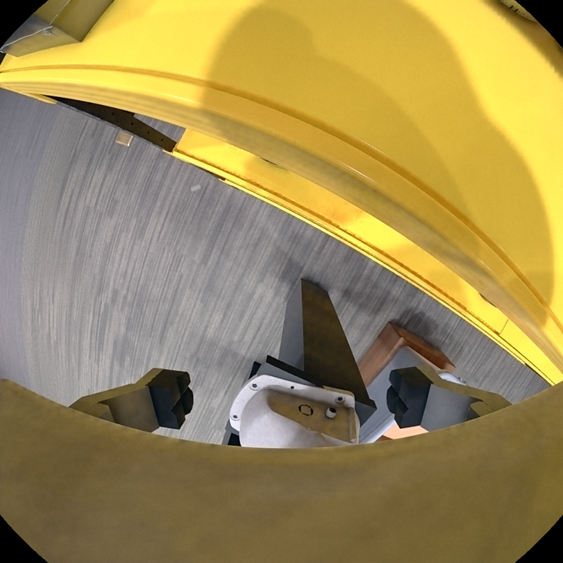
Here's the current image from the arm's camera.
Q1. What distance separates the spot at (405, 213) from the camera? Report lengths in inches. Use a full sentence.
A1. From the lens, the spot at (405, 213) is about 3.1in away.

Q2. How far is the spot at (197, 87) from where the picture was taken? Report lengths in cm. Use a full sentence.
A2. In this image, the depth of the spot at (197, 87) is roughly 6.6cm.

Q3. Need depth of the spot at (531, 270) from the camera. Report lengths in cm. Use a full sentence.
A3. The range from the camera to the spot at (531, 270) is 7.1cm.

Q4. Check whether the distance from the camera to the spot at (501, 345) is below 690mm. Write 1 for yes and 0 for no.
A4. 0

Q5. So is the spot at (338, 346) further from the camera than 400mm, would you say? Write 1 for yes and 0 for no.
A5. 1

